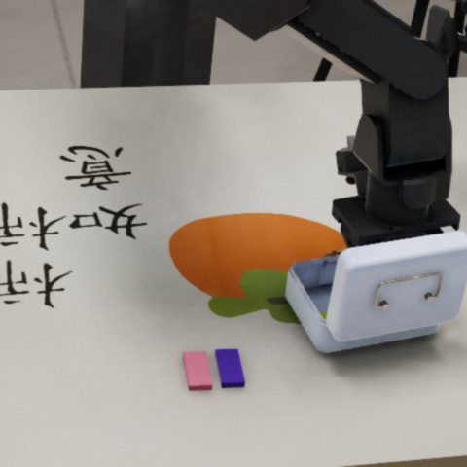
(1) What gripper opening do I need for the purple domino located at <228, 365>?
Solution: 0.02 meters
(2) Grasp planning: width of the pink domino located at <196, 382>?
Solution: 0.02 meters
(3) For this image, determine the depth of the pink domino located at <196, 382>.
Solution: 1.43 meters
